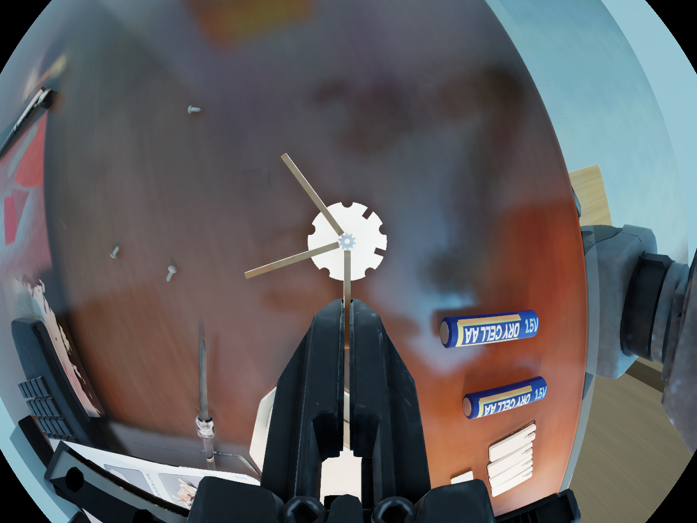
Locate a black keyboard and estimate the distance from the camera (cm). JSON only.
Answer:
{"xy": [93, 436], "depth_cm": 11.1}

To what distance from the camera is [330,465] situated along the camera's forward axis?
97 mm

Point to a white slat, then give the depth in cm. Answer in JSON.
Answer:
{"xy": [518, 455], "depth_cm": 12.6}

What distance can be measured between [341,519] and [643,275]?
25.8 cm

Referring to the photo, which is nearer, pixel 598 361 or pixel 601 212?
pixel 598 361

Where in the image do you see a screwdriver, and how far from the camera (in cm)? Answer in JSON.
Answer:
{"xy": [207, 421], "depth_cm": 11.0}

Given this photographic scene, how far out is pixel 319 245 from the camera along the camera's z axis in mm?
97

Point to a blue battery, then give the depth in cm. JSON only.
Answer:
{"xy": [471, 401], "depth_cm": 11.1}

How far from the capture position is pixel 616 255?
0.138 meters

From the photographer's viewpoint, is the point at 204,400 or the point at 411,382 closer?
the point at 411,382

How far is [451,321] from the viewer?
0.349ft

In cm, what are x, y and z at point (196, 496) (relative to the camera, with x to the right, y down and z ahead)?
(-1.8, 2.8, 2.0)

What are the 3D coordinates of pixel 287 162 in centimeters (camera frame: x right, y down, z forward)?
(-2.1, -3.4, 8.7)

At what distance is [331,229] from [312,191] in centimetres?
1.6

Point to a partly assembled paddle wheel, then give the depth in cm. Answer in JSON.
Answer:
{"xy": [348, 247], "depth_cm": 9.3}

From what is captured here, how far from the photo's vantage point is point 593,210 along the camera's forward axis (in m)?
0.418

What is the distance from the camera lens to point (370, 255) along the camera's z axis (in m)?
0.098

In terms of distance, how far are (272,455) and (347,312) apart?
0.179ft

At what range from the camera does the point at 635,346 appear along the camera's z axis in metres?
0.124

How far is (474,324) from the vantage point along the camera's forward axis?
105 millimetres

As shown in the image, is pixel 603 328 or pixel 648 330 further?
pixel 603 328

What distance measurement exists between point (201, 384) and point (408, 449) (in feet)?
0.347
